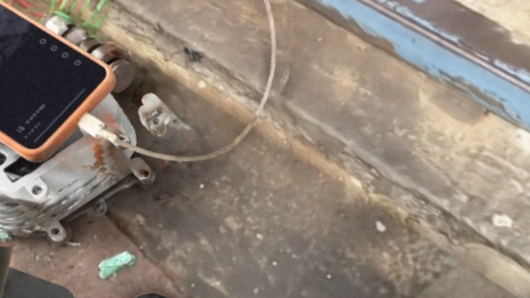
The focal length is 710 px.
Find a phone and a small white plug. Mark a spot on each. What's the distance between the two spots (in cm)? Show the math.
Phone: pixel (7, 47), depth ~ 47.6 cm
Small white plug: pixel (95, 126), depth ~ 45.0 cm
Offset in the image plane ~ 8.6 cm
Depth offset = 47.6 - 45.0 = 2.6 cm
Distance = sqrt(offset in the image plane**2 + depth offset**2) = sqrt(8.6**2 + 2.6**2) = 9.0 cm
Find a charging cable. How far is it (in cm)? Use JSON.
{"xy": [139, 150], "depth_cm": 45.3}
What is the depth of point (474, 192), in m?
0.484
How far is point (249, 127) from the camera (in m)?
0.501
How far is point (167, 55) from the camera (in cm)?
57.8
